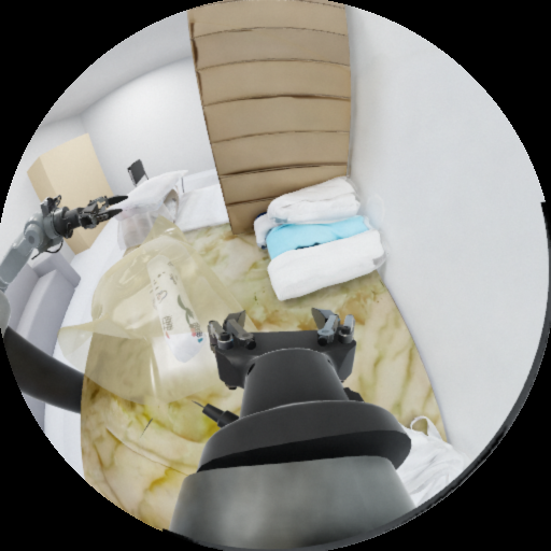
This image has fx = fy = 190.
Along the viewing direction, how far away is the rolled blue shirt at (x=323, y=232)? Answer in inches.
Its depth is about 15.6 inches.

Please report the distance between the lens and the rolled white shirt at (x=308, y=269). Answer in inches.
Roughly 13.1 inches from the viewpoint.

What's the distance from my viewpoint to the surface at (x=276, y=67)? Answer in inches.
Estimated at 8.3 inches.

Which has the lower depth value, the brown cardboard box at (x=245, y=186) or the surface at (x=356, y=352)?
Pretty sure it's the surface at (x=356, y=352).

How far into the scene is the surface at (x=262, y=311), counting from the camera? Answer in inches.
I'd say 14.0 inches.

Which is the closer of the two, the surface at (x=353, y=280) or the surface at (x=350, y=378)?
The surface at (x=350, y=378) is the nearer one.

